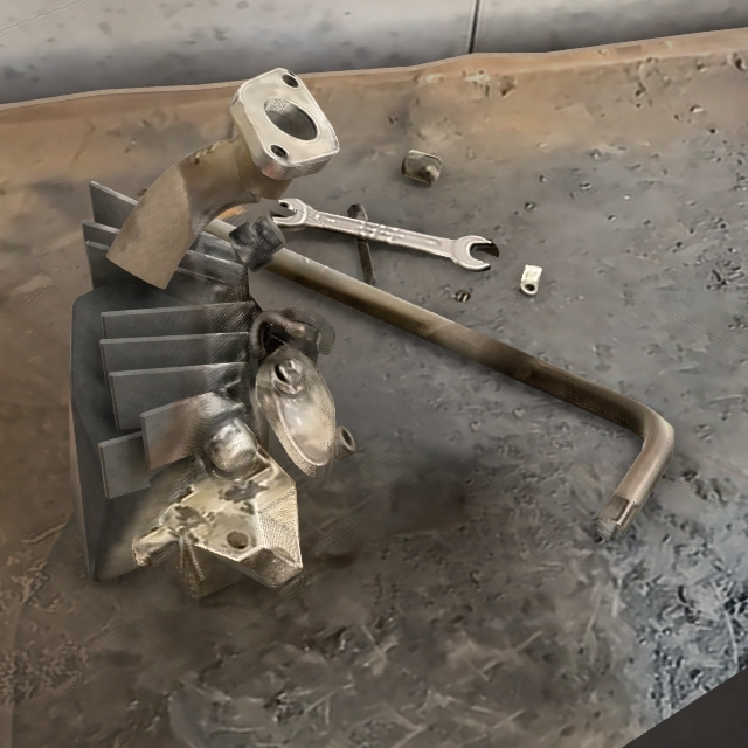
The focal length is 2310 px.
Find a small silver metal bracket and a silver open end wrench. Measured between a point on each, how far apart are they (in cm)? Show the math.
Small silver metal bracket: pixel (528, 290), depth ≈ 108.4 cm
Silver open end wrench: pixel (334, 224), depth ≈ 111.0 cm
Gap in the image plane ≈ 9.7 cm
Depth gap = 111.0 - 108.4 = 2.6 cm
Distance = sqrt(gap in the image plane^2 + depth gap^2) = sqrt(9.7^2 + 2.6^2) = 10.0 cm
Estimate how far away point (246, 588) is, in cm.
96.5
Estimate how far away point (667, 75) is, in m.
1.192
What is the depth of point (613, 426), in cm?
102.7
